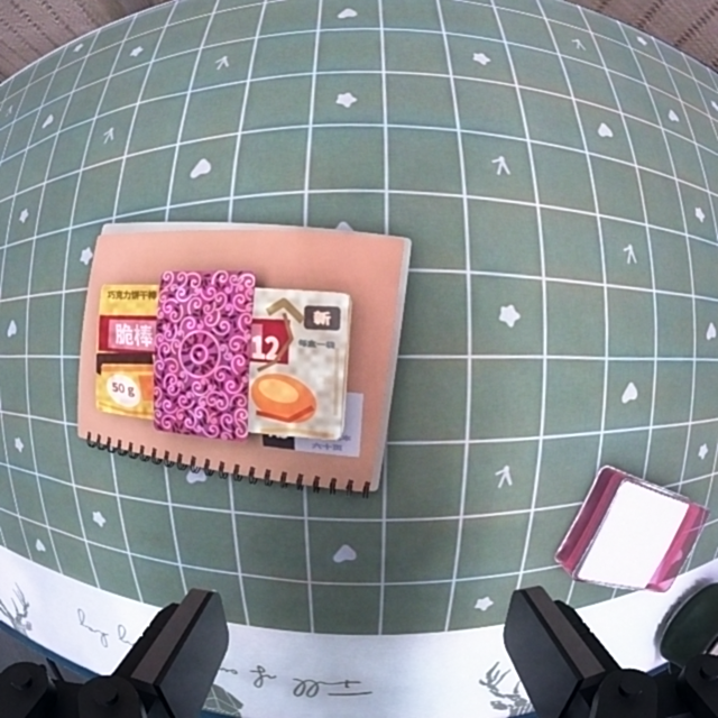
how far away is the yellow food box @ (295,370) from the camera in this shot
[A] 9.8 centimetres [B] 18.4 centimetres [C] 34.2 centimetres [D] 5.3 centimetres
B

How far does the camera sit from the pink patterned packet @ (196,367)?
[A] 29.2 centimetres [B] 11.4 centimetres [C] 18.3 centimetres
C

Camera distance of the spot at pixel (557,504)?
[A] 5.1 centimetres [B] 21.2 centimetres [C] 10.4 centimetres [D] 2.5 centimetres
B

Is the gap between the camera and the spot at pixel (548,373) smaller than 36 centimetres?
[A] Yes [B] No
A

Work out how far the spot at pixel (199,675) is from the camera's viewpoint.
[A] 8.6 centimetres [B] 5.8 centimetres
B

Distance of the yellow food box @ (295,370) relative to the pink patterned packet @ (196,367)?
[A] 2.7 centimetres [B] 1.4 centimetres [C] 0.7 centimetres [D] 5.4 centimetres
D

Tell me if the spot at pixel (143,259) is beyond 10 centimetres from the camera.
[A] No [B] Yes
B

Depth estimate for the spot at pixel (368,431), please.
[A] 20.4 centimetres [B] 44.2 centimetres
A

